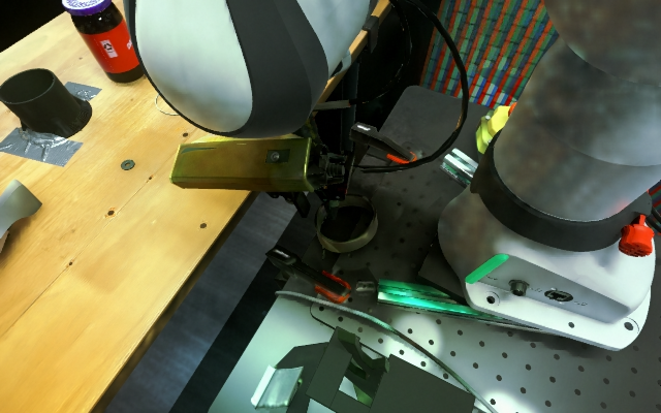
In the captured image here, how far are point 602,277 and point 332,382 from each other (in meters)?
0.249

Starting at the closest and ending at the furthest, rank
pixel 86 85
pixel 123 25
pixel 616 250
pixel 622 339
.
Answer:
pixel 616 250 < pixel 622 339 < pixel 123 25 < pixel 86 85

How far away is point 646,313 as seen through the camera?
0.357 meters

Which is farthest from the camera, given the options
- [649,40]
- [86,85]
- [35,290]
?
[86,85]

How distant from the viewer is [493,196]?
11.93 inches

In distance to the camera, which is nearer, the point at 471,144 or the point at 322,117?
the point at 471,144

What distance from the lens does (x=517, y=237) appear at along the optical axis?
308 mm

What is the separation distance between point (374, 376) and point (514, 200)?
182 mm

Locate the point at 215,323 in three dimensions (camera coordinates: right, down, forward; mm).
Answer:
(-407, 414, 1240)

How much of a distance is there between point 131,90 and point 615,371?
0.786 metres

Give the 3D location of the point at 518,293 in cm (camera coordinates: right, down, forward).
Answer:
(18.5, 8.5, 34.4)

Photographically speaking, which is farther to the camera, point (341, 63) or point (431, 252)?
point (431, 252)

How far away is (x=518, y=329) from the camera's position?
401 mm

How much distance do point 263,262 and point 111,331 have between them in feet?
3.164

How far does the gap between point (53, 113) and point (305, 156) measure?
1.599 ft

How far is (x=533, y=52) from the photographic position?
0.959m

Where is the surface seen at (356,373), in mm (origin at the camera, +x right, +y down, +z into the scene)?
(23, 149, 313)

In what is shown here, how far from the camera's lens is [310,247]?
469mm

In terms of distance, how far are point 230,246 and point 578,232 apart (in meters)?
1.276

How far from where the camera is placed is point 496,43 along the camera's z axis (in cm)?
98.8

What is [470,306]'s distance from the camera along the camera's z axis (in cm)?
37.6

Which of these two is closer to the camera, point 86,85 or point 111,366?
point 111,366

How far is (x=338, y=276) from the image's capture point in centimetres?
43.4
